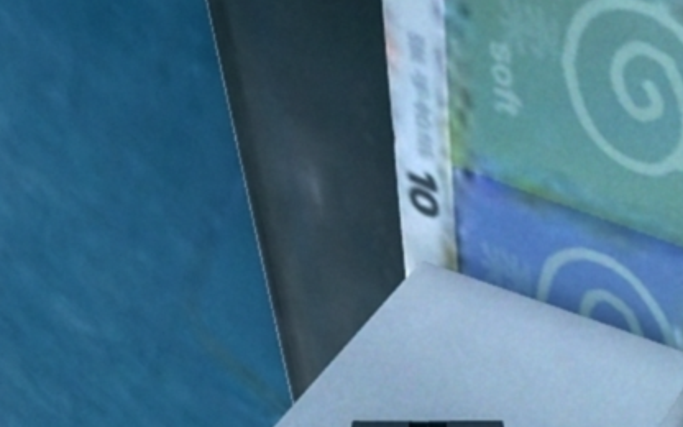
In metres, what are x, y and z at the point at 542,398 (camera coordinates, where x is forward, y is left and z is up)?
(0.243, -0.035, -0.032)

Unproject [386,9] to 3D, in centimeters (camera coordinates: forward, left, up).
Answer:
(24.2, -0.8, 3.5)

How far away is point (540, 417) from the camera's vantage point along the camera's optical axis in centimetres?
24.0

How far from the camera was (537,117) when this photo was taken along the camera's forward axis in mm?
236

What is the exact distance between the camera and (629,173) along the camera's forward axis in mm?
231

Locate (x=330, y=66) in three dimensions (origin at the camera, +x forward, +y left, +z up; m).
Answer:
(0.325, 0.002, 0.034)

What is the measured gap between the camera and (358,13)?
0.31 m

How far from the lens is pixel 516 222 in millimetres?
254

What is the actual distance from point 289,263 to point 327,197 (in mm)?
34

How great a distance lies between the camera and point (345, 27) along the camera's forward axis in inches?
12.36

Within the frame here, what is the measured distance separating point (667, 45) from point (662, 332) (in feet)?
0.20

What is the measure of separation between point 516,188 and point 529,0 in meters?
0.04

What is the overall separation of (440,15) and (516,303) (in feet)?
0.20

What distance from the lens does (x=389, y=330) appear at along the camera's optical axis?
10.29 inches

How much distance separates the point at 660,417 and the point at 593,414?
0.01 metres

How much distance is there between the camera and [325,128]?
339 mm

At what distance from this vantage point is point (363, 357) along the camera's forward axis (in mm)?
257
